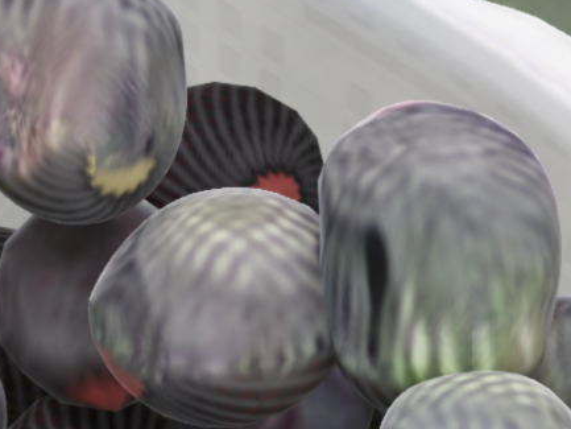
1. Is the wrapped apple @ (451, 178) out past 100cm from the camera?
Nope.
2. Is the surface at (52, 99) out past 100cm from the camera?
Nope.
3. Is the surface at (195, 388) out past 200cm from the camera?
Nope.
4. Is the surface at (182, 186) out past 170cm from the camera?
Nope.
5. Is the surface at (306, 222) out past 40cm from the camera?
Yep.
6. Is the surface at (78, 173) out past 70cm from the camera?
Yep.
